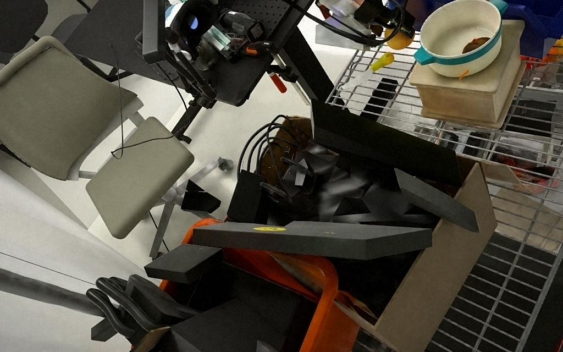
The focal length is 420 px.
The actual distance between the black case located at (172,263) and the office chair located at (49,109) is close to 1452 mm.
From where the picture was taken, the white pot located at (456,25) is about 764 mm away.
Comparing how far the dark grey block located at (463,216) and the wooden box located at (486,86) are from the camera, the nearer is the dark grey block.
